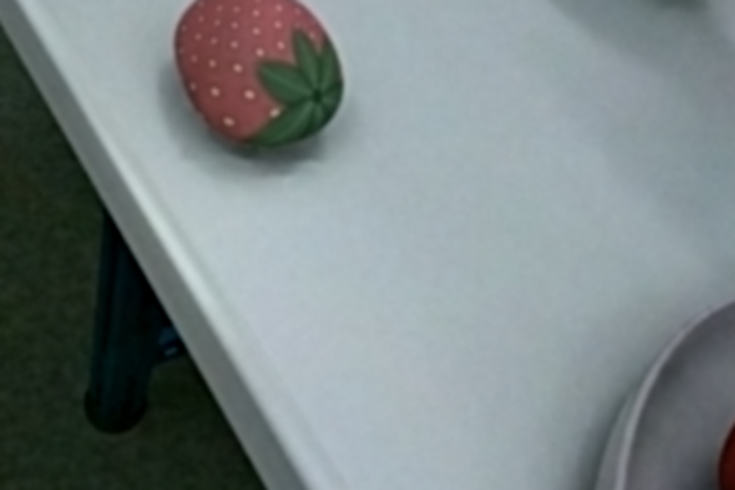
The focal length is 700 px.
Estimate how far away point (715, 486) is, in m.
0.193
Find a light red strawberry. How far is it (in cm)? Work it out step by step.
Location: (223, 53)
Edges: (189, 99), (325, 31)
Apparent size = sqrt((325 - 189)**2 + (99 - 31)**2) = 152 px
Real size ~ 4.7 cm
Depth = focal length * real size / apparent size = 700 * 4.7 / 152 = 21.6 cm
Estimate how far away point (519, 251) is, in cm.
23.0
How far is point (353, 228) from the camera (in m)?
0.218
